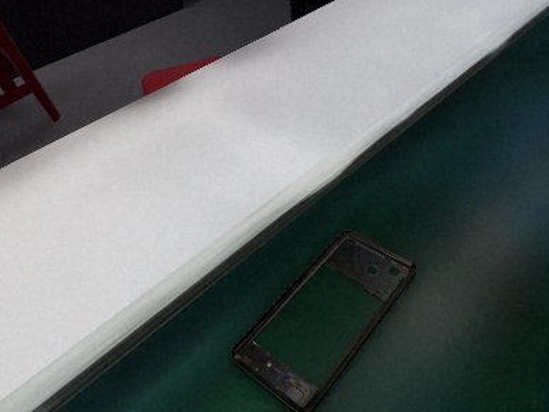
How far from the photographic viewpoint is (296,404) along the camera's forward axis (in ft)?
1.142

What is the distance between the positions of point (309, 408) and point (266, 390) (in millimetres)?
34

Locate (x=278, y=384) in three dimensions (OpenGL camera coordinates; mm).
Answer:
(3, -135, -360)

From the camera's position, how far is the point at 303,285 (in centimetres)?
42.4

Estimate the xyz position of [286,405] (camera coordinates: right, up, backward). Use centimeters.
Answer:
(0.9, -14.5, -34.5)

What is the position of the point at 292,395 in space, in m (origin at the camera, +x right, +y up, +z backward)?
(0.013, -0.140, -0.351)

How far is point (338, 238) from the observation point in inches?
18.01

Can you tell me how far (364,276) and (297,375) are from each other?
11.1 cm

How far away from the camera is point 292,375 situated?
1.192 ft

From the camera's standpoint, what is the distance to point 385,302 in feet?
1.325

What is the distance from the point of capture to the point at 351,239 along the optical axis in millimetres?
456

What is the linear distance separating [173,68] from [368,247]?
1126mm

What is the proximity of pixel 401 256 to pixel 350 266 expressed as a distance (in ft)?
0.156

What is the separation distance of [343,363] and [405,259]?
0.117 m

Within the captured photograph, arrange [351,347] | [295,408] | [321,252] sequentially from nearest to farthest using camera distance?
[295,408] → [351,347] → [321,252]

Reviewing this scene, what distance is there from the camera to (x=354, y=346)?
14.85 inches

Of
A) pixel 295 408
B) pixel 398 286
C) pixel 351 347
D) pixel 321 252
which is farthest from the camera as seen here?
pixel 321 252

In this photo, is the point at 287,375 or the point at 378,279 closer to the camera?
the point at 287,375

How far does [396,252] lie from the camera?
436 millimetres

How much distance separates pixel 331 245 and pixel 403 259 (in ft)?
0.222

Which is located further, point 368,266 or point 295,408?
point 368,266

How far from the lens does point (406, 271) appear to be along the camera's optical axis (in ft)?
1.398

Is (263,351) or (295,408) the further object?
(263,351)
